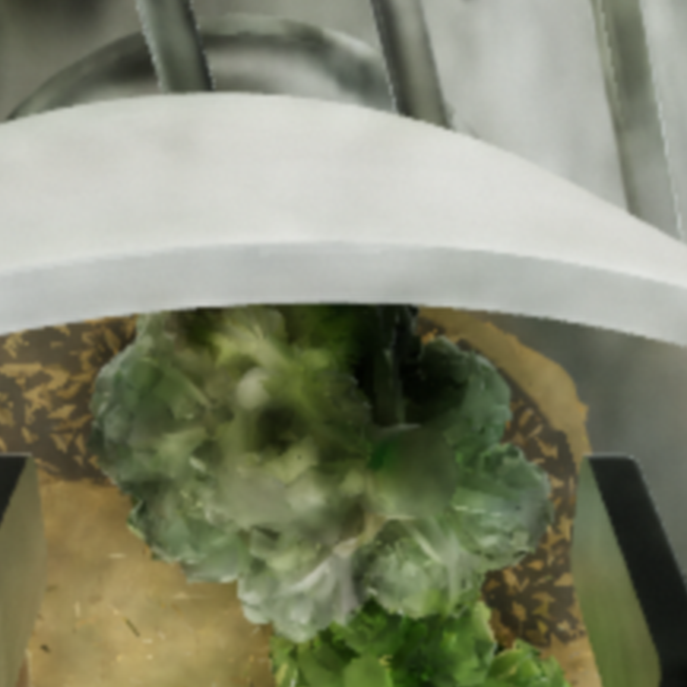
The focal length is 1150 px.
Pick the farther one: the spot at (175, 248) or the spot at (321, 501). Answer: spot at (321, 501)
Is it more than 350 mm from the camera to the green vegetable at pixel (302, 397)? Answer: no
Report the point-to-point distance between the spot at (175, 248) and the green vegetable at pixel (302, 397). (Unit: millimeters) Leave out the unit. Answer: 87
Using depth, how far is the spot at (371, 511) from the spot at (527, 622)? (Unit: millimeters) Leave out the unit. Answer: 65
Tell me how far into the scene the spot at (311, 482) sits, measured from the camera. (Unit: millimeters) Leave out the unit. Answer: 153
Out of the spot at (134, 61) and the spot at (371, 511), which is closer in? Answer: spot at (371, 511)
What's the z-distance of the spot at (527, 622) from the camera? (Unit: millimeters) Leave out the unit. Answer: 209
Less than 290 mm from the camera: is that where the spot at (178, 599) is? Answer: yes
